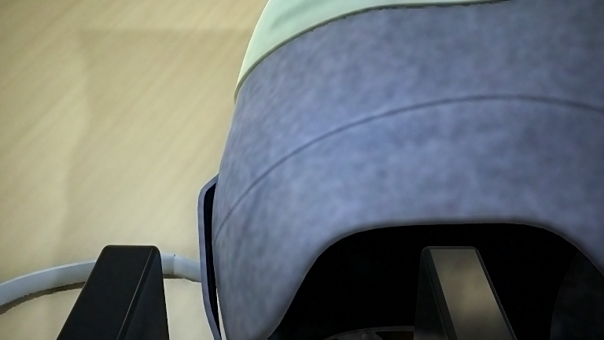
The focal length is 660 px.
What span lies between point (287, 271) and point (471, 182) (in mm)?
27

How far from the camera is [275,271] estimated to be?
3.62 inches

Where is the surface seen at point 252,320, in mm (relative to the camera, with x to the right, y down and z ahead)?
(-7, 22, 94)

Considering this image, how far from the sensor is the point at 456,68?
9.1 centimetres

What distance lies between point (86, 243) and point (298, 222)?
82mm

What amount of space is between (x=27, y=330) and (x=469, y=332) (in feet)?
0.353

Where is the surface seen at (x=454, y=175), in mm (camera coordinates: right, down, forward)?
(20, 1, 88)

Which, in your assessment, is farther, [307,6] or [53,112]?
[53,112]

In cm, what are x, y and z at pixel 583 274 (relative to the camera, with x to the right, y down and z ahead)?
(5.0, 1.8, 11.7)

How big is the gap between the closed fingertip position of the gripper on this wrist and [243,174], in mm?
23

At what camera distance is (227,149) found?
114mm

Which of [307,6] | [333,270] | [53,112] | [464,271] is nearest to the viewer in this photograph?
[464,271]

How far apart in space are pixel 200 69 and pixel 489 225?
9.2cm

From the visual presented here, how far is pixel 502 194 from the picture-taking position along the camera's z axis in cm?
8.7

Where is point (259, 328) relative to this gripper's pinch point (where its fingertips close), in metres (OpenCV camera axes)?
(-0.005, 0.003, 0.000)

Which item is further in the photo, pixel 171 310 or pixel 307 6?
pixel 171 310

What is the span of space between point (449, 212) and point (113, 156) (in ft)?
0.355

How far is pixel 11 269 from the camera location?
0.497 ft

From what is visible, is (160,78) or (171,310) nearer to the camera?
(171,310)

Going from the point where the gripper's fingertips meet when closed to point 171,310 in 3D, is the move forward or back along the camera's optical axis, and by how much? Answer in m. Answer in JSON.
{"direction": "forward", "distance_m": 0.053}

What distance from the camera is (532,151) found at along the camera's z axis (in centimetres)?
8.6

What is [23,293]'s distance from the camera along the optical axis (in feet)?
0.478

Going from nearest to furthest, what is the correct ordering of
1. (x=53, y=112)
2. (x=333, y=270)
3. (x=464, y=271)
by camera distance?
(x=464, y=271) < (x=333, y=270) < (x=53, y=112)

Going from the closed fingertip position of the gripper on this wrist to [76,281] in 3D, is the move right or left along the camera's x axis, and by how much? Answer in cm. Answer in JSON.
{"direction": "left", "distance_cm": 4.9}

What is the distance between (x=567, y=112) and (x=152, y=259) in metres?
0.057

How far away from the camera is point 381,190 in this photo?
0.294 feet

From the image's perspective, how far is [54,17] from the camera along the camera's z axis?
202 millimetres
